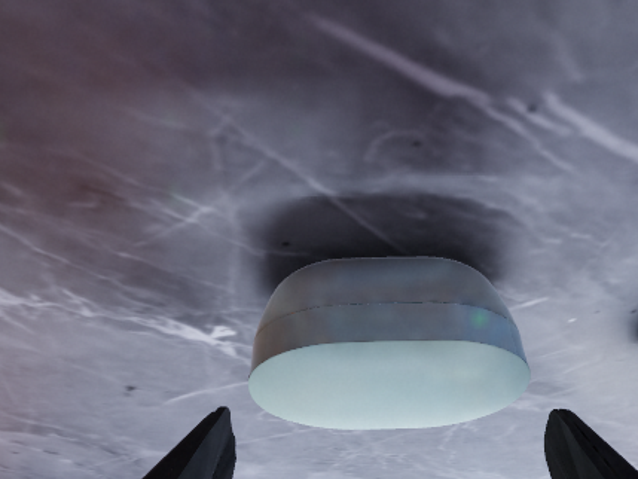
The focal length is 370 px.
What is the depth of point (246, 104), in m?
0.064
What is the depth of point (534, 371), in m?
0.128
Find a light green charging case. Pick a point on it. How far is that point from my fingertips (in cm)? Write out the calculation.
Where the fingertips would meet: pixel (385, 436), depth ≈ 8.9 cm
Light green charging case: pixel (363, 310), depth ≈ 7.1 cm
Ahead = object depth − fingertip depth = 7.1 − 8.9 = -1.8 cm
Right of the fingertips ≈ -0.5 cm
Down from the fingertips ≈ -3.5 cm
Distance = √(ahead² + right² + down²) = √((-1.8)² + (-0.5)² + (-3.5)²) = 4.0 cm
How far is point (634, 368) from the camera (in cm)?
12.7
